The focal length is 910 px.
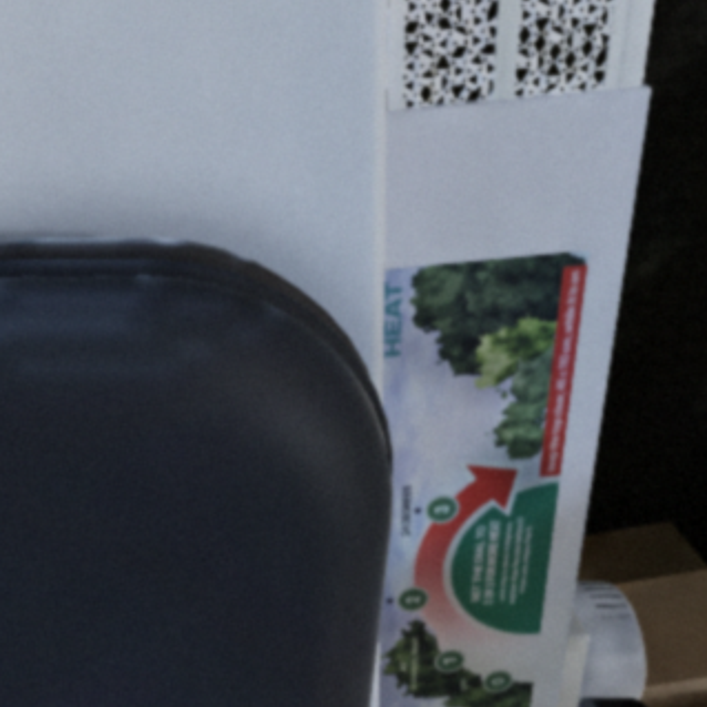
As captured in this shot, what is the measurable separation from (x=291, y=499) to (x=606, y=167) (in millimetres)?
237

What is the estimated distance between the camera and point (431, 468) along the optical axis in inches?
12.93

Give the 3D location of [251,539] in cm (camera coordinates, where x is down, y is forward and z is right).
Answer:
(1.7, 8.0, -0.9)

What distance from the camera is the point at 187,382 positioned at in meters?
0.075

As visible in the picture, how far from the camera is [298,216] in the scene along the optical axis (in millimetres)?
107

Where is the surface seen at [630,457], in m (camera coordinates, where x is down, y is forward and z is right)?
(0.127, 1.123, 0.314)

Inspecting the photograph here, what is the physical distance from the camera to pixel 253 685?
0.086 m

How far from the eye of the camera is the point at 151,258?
8.6 centimetres

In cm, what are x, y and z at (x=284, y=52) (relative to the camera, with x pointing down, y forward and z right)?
(-3.1, 10.0, -0.8)

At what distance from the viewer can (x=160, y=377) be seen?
75 millimetres

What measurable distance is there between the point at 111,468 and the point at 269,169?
0.043 m

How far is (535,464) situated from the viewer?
1.100 ft

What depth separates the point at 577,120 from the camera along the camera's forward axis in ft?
0.937

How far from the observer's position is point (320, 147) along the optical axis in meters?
0.104
